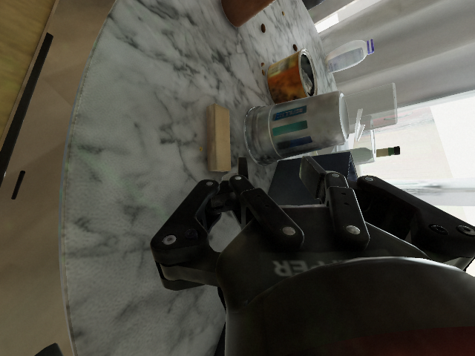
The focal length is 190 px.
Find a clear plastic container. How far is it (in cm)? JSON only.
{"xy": [377, 99], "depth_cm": 19.4}
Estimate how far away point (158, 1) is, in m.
0.184
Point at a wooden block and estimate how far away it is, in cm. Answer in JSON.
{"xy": [219, 122], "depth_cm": 21.7}
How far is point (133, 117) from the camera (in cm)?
16.0
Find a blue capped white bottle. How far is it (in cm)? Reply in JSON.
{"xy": [341, 58], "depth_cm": 62.5}
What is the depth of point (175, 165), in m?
0.187
